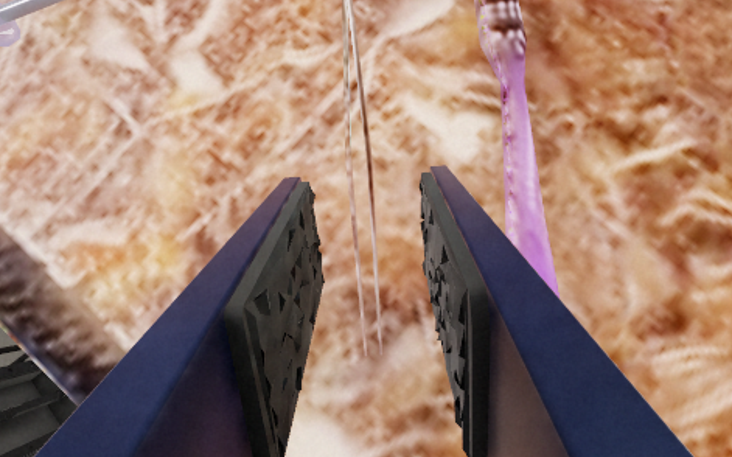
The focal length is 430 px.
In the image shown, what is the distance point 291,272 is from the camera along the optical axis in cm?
6.9

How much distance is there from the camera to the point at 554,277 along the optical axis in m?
0.109

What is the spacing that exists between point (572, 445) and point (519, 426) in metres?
0.011

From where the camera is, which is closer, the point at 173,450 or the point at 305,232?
the point at 173,450

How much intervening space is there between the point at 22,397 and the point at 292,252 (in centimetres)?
86.6

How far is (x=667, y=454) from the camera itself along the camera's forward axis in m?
0.025

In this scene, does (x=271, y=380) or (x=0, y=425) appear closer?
(x=271, y=380)

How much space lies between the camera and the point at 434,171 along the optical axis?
0.088 m

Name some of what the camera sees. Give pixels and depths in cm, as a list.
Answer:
- purple toothbrush (519, 184): 11.0 cm

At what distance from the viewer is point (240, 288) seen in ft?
0.169

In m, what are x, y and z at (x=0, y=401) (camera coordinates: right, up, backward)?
(-0.537, -0.254, -0.681)

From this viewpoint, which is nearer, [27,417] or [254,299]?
[254,299]

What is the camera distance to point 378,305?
11.7 cm

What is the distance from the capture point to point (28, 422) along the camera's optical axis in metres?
0.696

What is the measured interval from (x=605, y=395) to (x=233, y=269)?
0.137 ft

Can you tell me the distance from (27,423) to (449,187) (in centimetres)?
86.1

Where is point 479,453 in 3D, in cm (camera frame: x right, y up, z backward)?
(1.4, -2.8, -5.4)

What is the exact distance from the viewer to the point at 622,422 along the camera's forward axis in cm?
2.8
